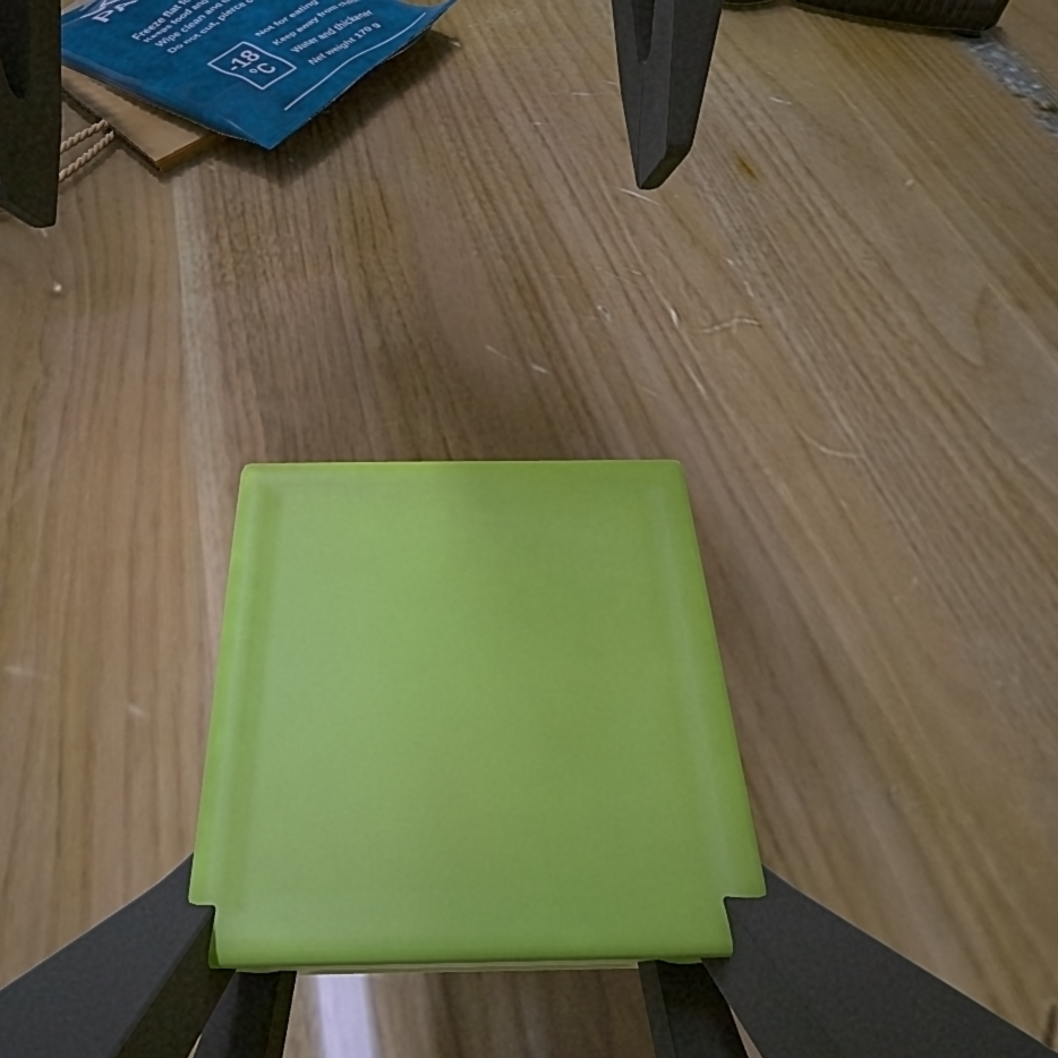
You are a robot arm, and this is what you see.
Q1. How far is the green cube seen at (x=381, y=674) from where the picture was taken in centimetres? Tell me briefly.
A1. Around 8.5 centimetres.

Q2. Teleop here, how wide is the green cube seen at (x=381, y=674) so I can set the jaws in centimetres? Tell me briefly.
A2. Approximately 5.3 centimetres.

